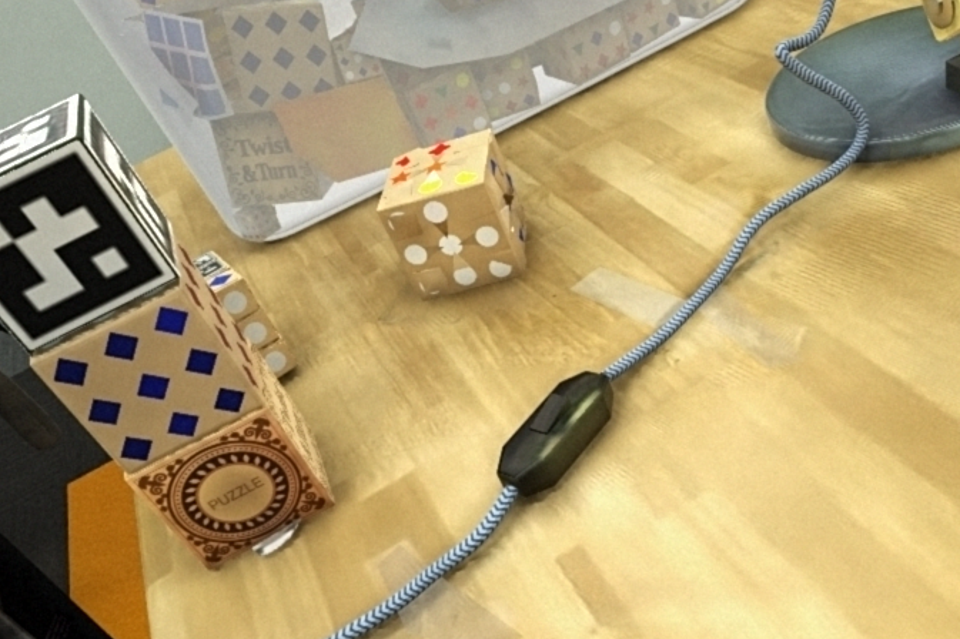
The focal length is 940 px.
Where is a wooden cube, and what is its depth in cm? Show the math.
Location: (442, 226)
Edge pixels: (432, 146), (472, 288)
Apparent size = √((472 − 432)² + (288 − 146)²) = 148 px
True size ≈ 7.6 cm
Depth = focal length × true size ÷ apparent size = 940 × 7.6 ÷ 148 = 48.3 cm
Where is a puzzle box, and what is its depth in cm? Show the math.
Location: (224, 509)
Edge pixels: (172, 530), (299, 413)
Apparent size = √((299 − 172)² + (530 − 413)²) = 173 px
True size ≈ 7.3 cm
Depth = focal length × true size ÷ apparent size = 940 × 7.3 ÷ 173 = 39.7 cm
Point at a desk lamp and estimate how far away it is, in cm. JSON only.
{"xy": [848, 77], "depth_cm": 49.5}
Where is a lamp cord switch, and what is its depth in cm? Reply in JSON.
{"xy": [574, 410], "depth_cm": 36.1}
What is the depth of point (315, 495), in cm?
38.4
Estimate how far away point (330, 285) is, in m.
0.536
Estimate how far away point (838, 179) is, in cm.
45.2
